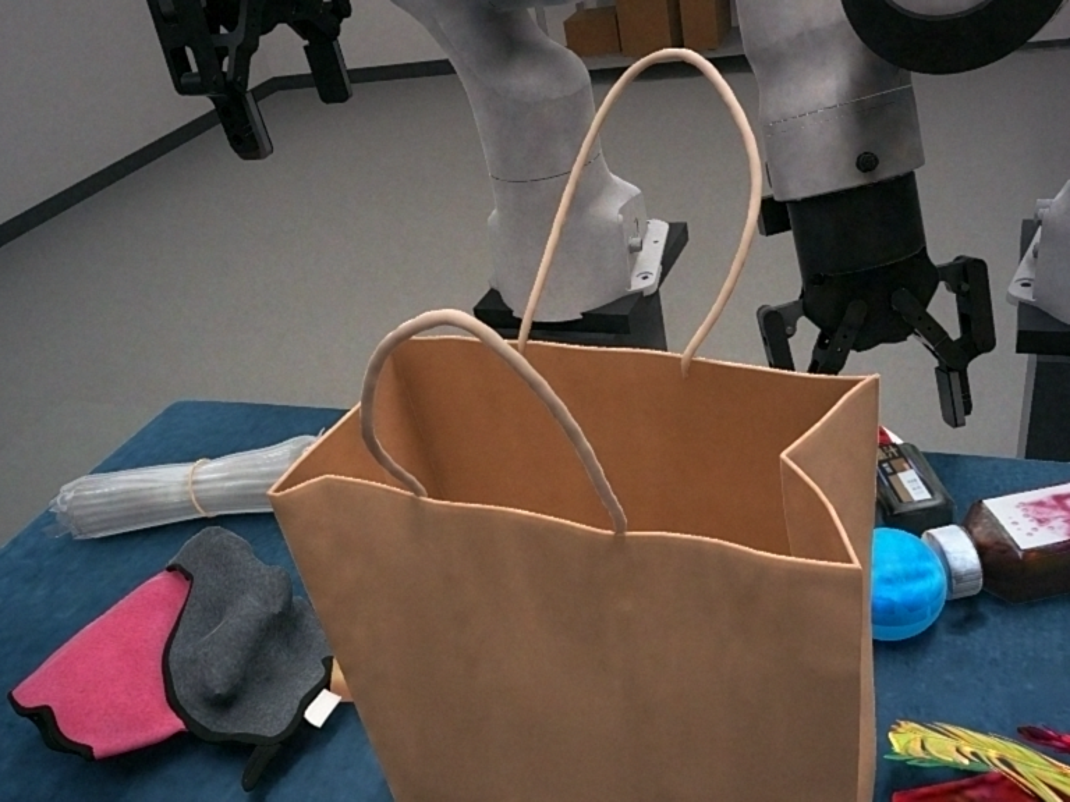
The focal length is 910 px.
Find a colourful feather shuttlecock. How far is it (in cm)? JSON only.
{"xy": [1053, 781], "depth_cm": 39.6}
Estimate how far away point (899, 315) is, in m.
0.564
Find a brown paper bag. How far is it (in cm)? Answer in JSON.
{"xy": [654, 611], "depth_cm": 29.6}
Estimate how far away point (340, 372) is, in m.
2.430
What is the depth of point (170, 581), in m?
0.643
